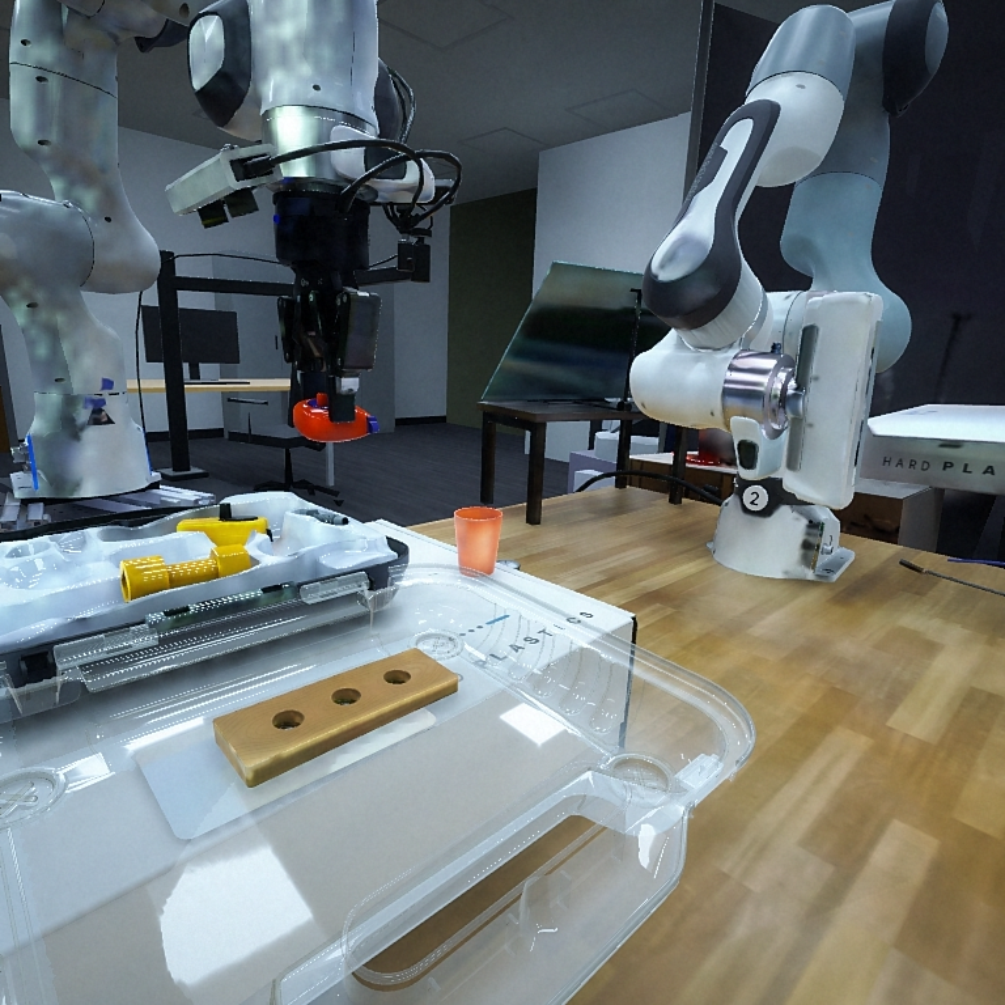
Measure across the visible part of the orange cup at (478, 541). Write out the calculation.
Real span ≈ 3.4 cm
Edge pixels: (457, 541), (498, 541)
Apparent span = 498 - 457 = 41 px
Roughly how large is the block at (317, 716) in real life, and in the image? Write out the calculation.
Real span ≈ 11.5 cm
Edge pixels: (225, 756), (440, 664)
Apparent span = √((440 - 225)² + (756 - 664)²) = 234 px
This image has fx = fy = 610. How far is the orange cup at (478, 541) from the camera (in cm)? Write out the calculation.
Distance from the camera = focal length · real span / apparent span = 610 · 3.4 / 41 = 50.6 cm
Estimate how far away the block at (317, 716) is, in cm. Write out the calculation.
Distance from the camera = focal length · real span / apparent span = 610 · 11.5 / 234 = 30.0 cm
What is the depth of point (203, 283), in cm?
121.2
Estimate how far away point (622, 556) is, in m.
0.926
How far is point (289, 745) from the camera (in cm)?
26.5
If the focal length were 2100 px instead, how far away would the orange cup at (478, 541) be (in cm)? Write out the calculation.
Distance from the camera = focal length · real span / apparent span = 2100 · 3.4 / 41 = 174.1 cm
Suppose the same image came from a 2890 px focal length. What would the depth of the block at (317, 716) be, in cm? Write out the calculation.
Distance from the camera = focal length · real span / apparent span = 2890 · 11.5 / 234 = 142.0 cm
